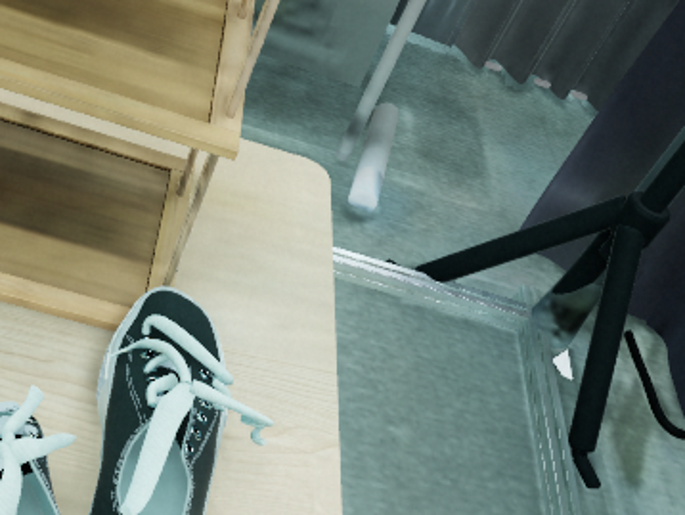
Tell me the distance from the camera to the spot at <481, 429>.
Answer:
Approx. 1.94 m
Is the spot at <66, 217> nearer the camera than the spot at <391, 215> is? Return a boolean.
Answer:
True
How far would I have to move to get from the spot at <481, 429> to the spot at <391, 215> in a straight line?
Answer:
Approx. 0.64 m
What's the camera depth reading for the spot at <397, 357>?
Answer:
Approx. 2.01 m
What is the direct line distance between the spot at <397, 357> and the spot at <349, 213>?
Answer:
Approx. 0.45 m
